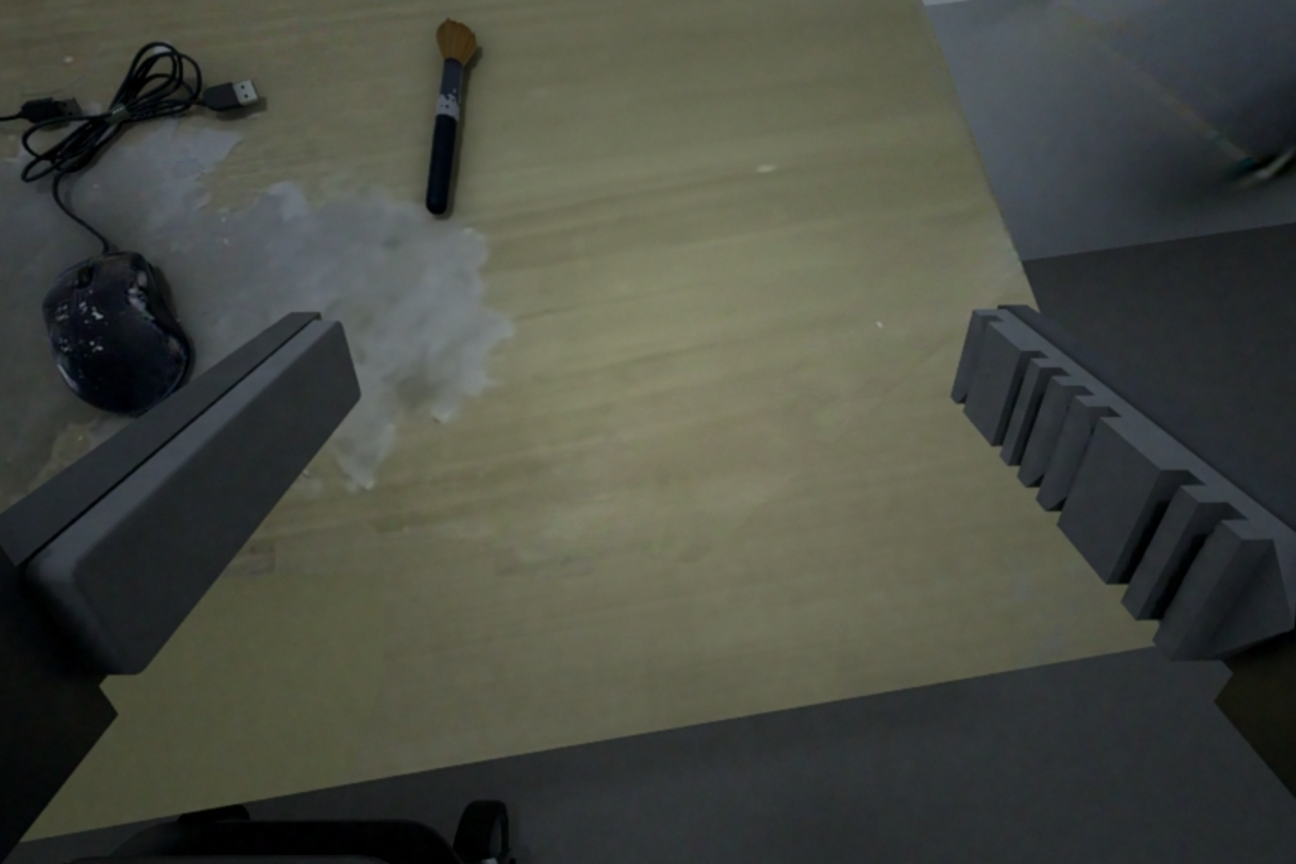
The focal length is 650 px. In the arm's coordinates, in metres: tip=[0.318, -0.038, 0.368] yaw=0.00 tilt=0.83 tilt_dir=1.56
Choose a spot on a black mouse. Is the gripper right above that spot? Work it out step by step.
Black mouse: at (128, 360)
Spot straight below the gripper: (651, 560)
Error right in the picture ≈ -0.289 m
Error up in the picture ≈ 0.108 m
Picture right, in the arm's axes = (cos(yaw), sin(yaw)) = (cos(0.00), sin(0.00)) = (1.000, 0.000)
Picture up, in the arm's axes = (-sin(yaw), cos(yaw)) = (0.000, 1.000)
Move = error right * picture right + error up * picture up = -0.289 * (1.000, 0.000) + 0.108 * (0.000, 1.000) = (-0.289, 0.108) m
New position = tip + move = (0.318, -0.038) + (-0.289, 0.108) = (0.029, 0.070) m
Distance to move = sqrt((-0.289)^2 + 0.108^2) = 0.309 m
Lined up (within 0.02 m)? 0.309 >= 0.02, so no
